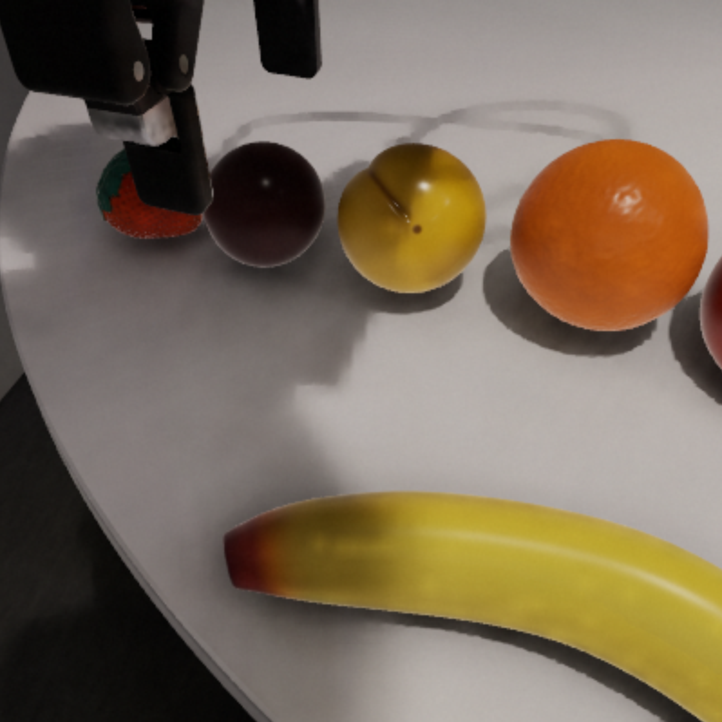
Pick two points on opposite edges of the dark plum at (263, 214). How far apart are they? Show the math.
Real size ≈ 5.2 cm
Opposite edges: (254, 265), (276, 143)
Size in the image = √((276 - 254)² + (265 - 143)²) = 124 px
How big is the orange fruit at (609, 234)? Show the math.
Real size ≈ 6.9 cm
Opposite edges: (609, 139), (609, 331)
Size in the image = 331 - 139 = 192 px
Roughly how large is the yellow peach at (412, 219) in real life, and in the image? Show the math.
Real size ≈ 5.8 cm
Opposite edges: (356, 267), (470, 170)
Size in the image = √((470 - 356)² + (267 - 170)²) = 150 px
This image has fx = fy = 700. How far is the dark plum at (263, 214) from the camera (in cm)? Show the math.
Depth = focal length × real size / size in the image = 700 × 5.2 / 124 = 29.4 cm
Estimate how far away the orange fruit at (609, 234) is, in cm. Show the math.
Depth = focal length × real size / size in the image = 700 × 6.9 / 192 = 25.2 cm
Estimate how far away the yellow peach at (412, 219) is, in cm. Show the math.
Depth = focal length × real size / size in the image = 700 × 5.8 / 150 = 27.1 cm
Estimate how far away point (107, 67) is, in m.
0.142
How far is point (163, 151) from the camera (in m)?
0.186
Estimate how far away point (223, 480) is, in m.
0.244
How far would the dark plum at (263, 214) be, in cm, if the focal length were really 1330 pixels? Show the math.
Depth = focal length × real size / size in the image = 1330 × 5.2 / 124 = 55.8 cm
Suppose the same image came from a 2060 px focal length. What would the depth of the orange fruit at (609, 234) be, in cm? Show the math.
Depth = focal length × real size / size in the image = 2060 × 6.9 / 192 = 74.0 cm
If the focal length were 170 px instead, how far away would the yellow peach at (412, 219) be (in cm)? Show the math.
Depth = focal length × real size / size in the image = 170 × 5.8 / 150 = 6.6 cm
